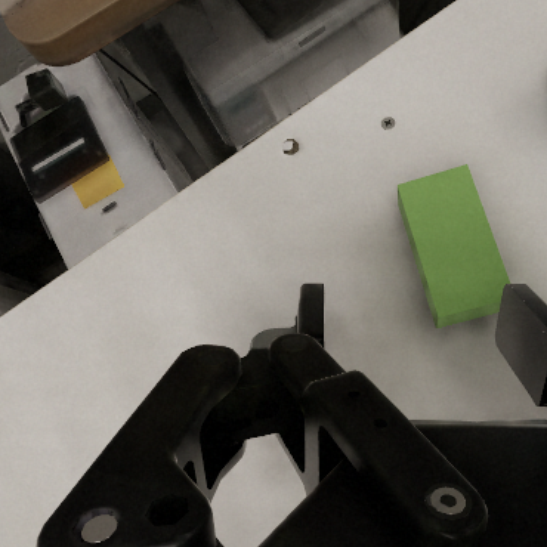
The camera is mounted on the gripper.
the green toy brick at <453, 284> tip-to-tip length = 6.6 centimetres
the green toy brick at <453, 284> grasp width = 3.4 centimetres
